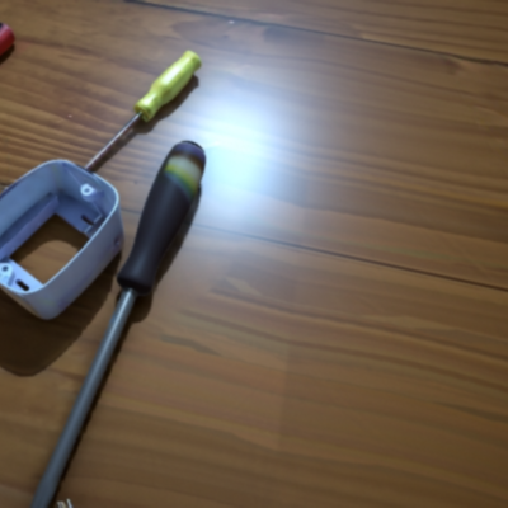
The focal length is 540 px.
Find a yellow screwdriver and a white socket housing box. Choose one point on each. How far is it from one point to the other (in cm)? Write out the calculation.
Yellow screwdriver: at (167, 92), depth: about 39.7 cm
White socket housing box: at (69, 196), depth: about 36.8 cm
Offset across the image: about 10.4 cm
Depth offset = 39.7 - 36.8 = 2.9 cm
Straight-line distance = sqrt(offset across the image^2 + depth offset^2) = sqrt(10.4^2 + 2.9^2) = 10.8 cm
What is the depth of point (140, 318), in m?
0.33
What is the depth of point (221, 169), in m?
0.38
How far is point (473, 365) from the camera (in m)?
0.32
